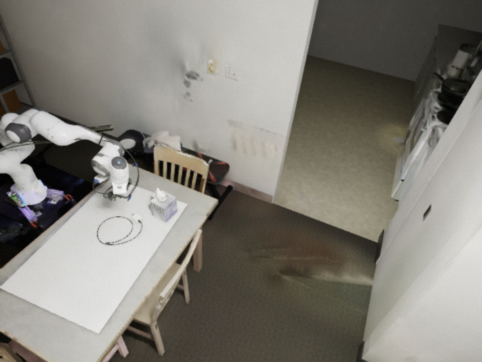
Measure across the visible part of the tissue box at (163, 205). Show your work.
Physical size: about 16.3 cm
Endpoints: (154, 196), (173, 215)
Size in pixels = sqrt((173 - 154)^2 + (215 - 196)^2) = 27 px
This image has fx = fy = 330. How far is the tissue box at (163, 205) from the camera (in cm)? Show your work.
Distance = focal length * physical size / size in pixels = 330 * 16.3 / 27 = 199.2 cm
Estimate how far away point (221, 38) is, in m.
2.425
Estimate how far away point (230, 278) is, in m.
2.637
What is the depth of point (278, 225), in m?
3.073
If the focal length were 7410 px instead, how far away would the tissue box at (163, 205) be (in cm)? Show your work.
Distance = focal length * physical size / size in pixels = 7410 * 16.3 / 27 = 4473.4 cm
